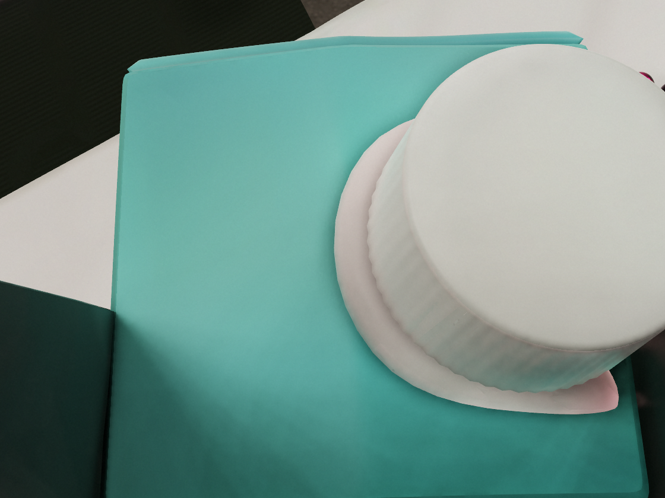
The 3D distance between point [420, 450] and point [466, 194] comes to 2.5 centimetres.
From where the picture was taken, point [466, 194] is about 6.7 centimetres away.
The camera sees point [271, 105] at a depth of 8.8 centimetres.
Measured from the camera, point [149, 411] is 8.1 centimetres away.
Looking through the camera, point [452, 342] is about 7.0 centimetres away.
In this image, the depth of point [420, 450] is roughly 7.6 centimetres.
